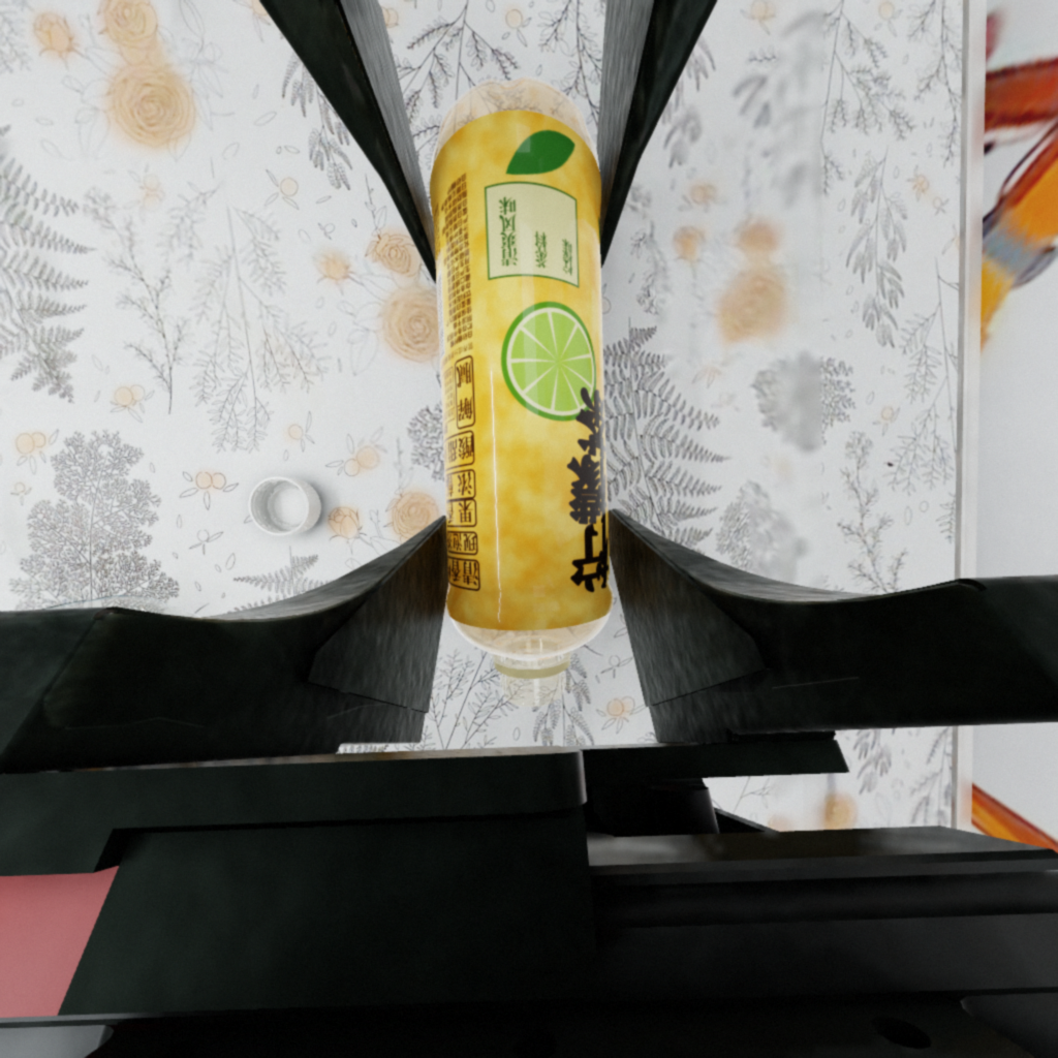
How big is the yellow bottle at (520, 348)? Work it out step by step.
True size: about 19.6 cm
Edges: (512, 80), (531, 706)
Size in pixels = sqrt((531 - 512)^2 + (706 - 80)^2) = 626 px
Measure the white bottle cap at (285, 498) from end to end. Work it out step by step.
True size: about 3.2 cm
Edges: (279, 536), (289, 478)
Size in pixels = sqrt((289 - 279)^2 + (536 - 478)^2) = 59 px
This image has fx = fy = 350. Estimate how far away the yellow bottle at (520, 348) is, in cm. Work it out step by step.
Depth = focal length * true size / size in pixels = 350 * 19.6 / 626 = 11.0 cm
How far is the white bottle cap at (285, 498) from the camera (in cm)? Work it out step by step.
Depth = focal length * true size / size in pixels = 350 * 3.2 / 59 = 19.0 cm
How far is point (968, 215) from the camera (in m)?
0.222
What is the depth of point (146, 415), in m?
0.197
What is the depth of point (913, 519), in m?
0.219
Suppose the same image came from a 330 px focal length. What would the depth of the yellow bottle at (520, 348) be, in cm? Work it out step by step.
Depth = focal length * true size / size in pixels = 330 * 19.6 / 626 = 10.3 cm
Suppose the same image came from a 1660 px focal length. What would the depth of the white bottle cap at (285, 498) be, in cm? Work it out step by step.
Depth = focal length * true size / size in pixels = 1660 * 3.2 / 59 = 90.0 cm
